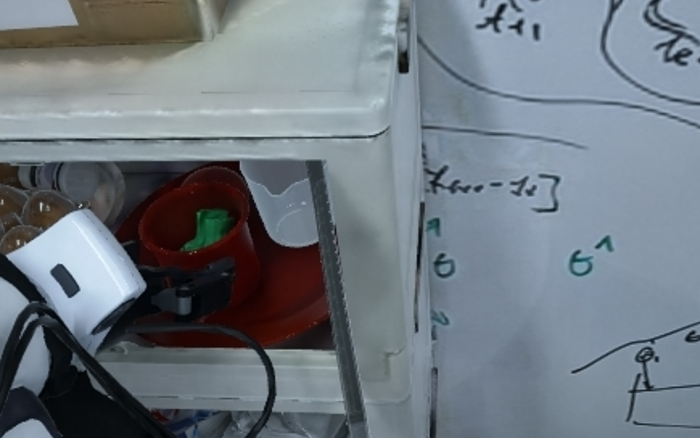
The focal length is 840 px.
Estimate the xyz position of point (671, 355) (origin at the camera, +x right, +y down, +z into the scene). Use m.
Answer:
(0.405, 0.171, 1.044)

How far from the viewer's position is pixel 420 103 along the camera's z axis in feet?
2.74

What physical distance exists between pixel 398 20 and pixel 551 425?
798mm

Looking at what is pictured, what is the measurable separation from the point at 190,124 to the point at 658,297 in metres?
0.68

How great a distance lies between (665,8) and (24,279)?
1.875 ft

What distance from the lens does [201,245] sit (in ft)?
2.40

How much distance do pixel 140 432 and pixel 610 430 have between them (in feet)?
2.65

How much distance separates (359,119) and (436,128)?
0.39 meters

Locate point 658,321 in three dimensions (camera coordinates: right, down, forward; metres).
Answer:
(0.375, 0.124, 1.005)

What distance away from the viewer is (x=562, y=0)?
2.431ft

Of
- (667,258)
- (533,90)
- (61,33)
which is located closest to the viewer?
(61,33)

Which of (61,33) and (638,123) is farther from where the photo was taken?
(638,123)

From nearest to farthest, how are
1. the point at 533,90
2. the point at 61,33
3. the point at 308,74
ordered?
the point at 308,74 → the point at 61,33 → the point at 533,90

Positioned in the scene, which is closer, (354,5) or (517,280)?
(354,5)

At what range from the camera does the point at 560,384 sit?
1109mm

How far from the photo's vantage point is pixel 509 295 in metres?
1.01

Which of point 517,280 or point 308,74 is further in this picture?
point 517,280

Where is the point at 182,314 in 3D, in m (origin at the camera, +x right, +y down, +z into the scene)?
(-0.118, 0.068, 0.597)

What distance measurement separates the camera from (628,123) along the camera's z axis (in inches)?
32.26

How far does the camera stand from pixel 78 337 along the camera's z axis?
50.9 cm

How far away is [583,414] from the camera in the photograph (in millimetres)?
1149

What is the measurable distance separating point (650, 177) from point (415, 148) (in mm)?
265

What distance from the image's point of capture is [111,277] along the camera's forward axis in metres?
0.51
